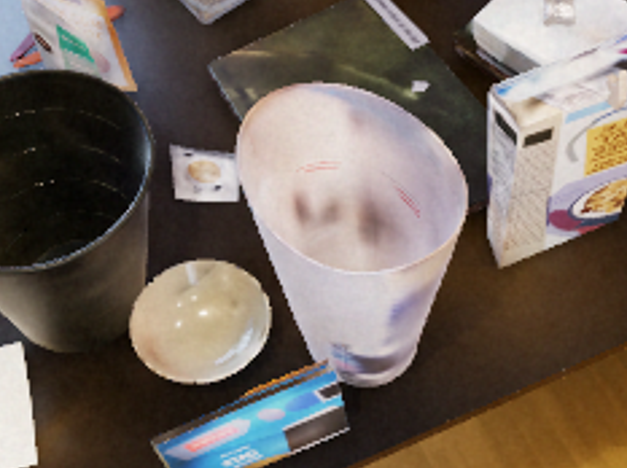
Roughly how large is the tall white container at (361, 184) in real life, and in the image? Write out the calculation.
True size ≈ 30.1 cm
Edges: (313, 83), (416, 341)
Size in the image = √((416 − 313)² + (341 − 83)²) = 278 px
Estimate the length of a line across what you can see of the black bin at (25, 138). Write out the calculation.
True size ≈ 29.1 cm
Edges: (15, 324), (35, 70)
Size in the image = √((35 − 15)² + (324 − 70)²) = 255 px
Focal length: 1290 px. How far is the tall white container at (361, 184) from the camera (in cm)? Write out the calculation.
Distance from the camera = focal length × true size / size in the image = 1290 × 30.1 / 278 = 139.7 cm
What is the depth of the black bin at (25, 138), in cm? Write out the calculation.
Distance from the camera = focal length × true size / size in the image = 1290 × 29.1 / 255 = 147.2 cm
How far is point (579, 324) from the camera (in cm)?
153.7
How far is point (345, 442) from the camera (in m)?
1.475
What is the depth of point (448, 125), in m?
1.690
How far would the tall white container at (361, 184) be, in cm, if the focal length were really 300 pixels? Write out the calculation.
Distance from the camera = focal length × true size / size in the image = 300 × 30.1 / 278 = 32.5 cm
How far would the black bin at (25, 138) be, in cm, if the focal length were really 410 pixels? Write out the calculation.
Distance from the camera = focal length × true size / size in the image = 410 × 29.1 / 255 = 46.8 cm
